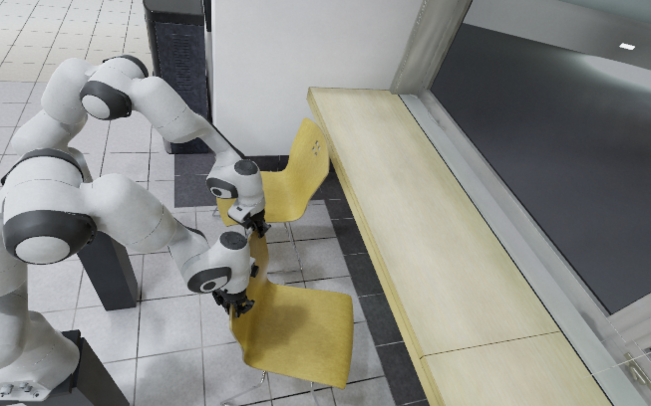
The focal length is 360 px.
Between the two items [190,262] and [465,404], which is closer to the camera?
[190,262]

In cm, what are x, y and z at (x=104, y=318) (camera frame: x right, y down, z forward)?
(-111.2, 58.3, 176.5)

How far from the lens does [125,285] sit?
1666 mm

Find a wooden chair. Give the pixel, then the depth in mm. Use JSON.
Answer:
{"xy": [276, 340], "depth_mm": 1451}

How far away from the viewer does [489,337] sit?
4.361ft

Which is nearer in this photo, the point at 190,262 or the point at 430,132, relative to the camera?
the point at 190,262

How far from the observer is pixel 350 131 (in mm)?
2019

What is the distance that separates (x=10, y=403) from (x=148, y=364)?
2.737 ft

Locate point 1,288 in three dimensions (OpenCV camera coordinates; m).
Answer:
(-0.577, 0.152, 0.618)

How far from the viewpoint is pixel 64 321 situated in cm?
171.4

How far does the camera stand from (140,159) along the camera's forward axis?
253.9cm

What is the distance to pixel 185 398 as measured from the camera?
1616mm

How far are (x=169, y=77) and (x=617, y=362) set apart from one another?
257.8 centimetres

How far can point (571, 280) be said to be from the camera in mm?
1518

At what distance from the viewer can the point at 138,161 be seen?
8.276 ft

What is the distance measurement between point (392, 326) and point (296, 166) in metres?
1.060

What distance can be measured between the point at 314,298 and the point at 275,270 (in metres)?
0.624

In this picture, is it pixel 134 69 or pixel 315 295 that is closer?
pixel 134 69
